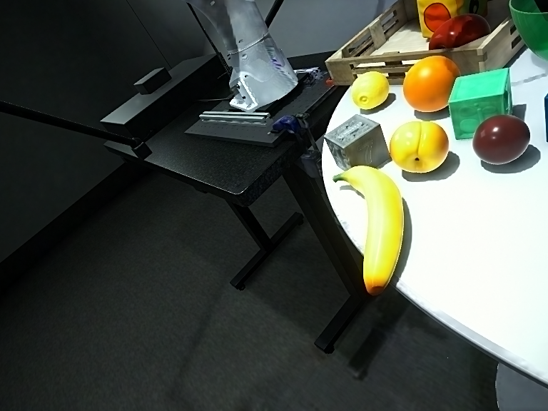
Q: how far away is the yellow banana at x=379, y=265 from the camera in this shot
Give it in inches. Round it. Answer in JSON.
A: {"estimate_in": 13}
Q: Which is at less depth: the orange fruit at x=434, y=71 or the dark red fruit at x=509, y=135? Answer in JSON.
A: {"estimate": "dark red fruit"}
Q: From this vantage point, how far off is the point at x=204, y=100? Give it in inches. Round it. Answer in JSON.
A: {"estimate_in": 53}
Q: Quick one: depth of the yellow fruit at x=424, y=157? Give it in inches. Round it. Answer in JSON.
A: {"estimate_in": 15}
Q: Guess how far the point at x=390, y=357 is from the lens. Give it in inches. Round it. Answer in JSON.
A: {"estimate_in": 53}
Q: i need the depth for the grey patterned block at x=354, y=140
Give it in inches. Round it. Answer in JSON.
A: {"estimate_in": 17}
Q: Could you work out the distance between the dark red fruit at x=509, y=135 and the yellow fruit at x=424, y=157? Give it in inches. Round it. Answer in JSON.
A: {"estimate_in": 3}
